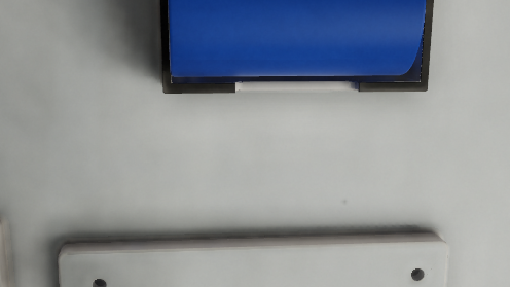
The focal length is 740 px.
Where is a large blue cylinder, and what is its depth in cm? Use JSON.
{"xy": [260, 27], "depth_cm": 16.5}
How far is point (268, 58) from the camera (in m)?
0.171
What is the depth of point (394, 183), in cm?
21.3
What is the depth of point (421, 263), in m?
0.212
